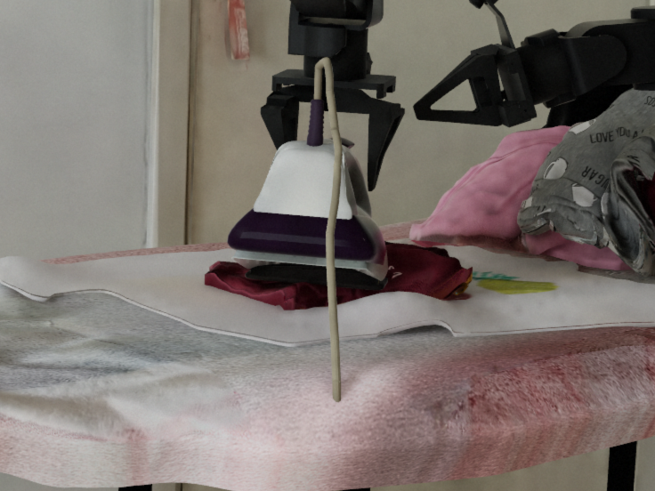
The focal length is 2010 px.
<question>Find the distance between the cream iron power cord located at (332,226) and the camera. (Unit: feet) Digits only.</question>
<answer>5.4</answer>
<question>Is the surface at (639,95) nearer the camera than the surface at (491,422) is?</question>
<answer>no</answer>
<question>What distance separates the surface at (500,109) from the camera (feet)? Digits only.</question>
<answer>6.1</answer>
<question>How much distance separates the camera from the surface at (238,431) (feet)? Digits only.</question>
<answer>5.0</answer>
